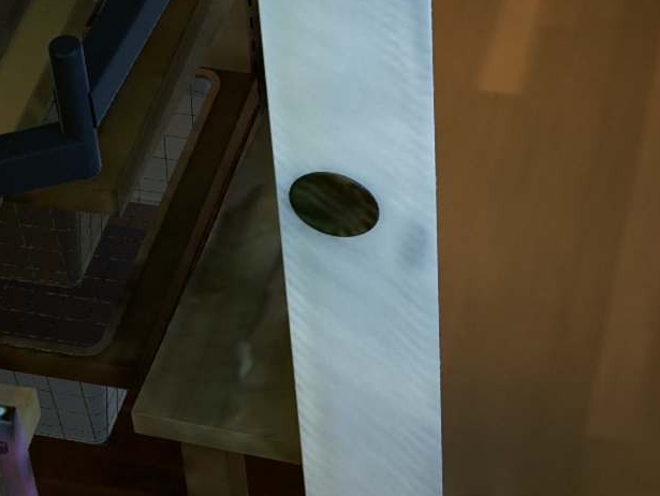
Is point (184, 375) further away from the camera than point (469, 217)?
yep
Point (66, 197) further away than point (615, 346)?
yep
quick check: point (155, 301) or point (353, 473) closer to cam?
Measured from the camera, the closer of point (155, 301) and point (353, 473) is point (353, 473).
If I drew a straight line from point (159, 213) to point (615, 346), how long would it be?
Measured point to point, point (159, 213) and point (615, 346) are 0.81 meters apart.
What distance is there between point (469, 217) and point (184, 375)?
A string stretched from point (469, 217) to point (184, 375) would measure 0.59 meters.
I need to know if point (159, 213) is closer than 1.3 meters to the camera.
nope
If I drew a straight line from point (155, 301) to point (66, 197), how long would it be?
Point (66, 197) lies at a distance from point (155, 301) of about 0.23 meters.
